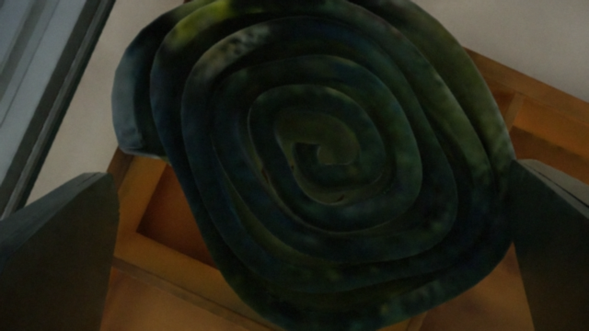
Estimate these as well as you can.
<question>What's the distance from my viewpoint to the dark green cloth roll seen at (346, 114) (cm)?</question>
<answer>~14.3 centimetres</answer>
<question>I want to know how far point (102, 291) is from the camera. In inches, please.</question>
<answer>~5.6 inches</answer>
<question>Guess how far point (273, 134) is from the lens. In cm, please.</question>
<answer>~15.0 centimetres</answer>
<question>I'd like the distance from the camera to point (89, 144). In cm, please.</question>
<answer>~22.6 centimetres</answer>
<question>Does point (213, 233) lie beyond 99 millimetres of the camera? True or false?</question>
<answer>true</answer>
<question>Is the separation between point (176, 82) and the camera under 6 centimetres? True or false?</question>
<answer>false</answer>
